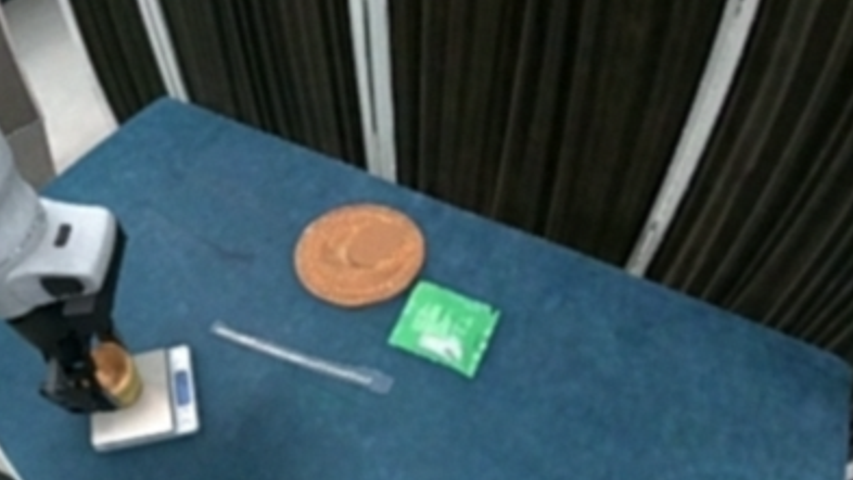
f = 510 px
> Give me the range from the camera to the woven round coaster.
604 millimetres.
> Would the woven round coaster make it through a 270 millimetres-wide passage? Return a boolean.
True
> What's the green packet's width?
97 millimetres.
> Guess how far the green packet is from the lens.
525 millimetres.
